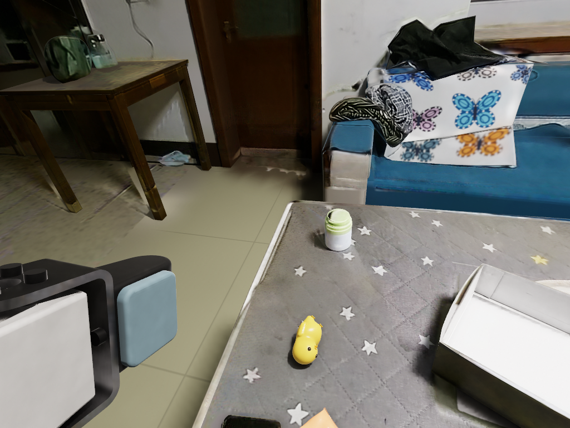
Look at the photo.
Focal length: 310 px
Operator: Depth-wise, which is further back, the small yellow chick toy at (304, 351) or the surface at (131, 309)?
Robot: the small yellow chick toy at (304, 351)
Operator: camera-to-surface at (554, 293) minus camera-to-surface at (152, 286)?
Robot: 37.2 centimetres
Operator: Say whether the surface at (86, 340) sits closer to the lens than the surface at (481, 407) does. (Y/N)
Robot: Y
